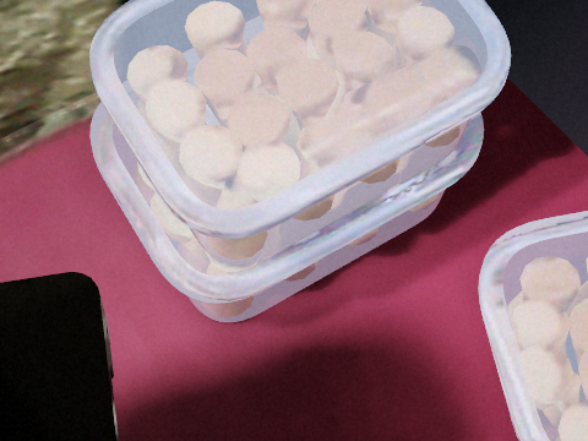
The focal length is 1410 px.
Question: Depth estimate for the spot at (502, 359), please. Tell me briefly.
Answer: Estimated at 41.3 cm.

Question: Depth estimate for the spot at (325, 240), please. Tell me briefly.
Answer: Somewhere near 43.1 cm.

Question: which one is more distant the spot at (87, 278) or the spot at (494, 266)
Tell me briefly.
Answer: Probably the spot at (494, 266).

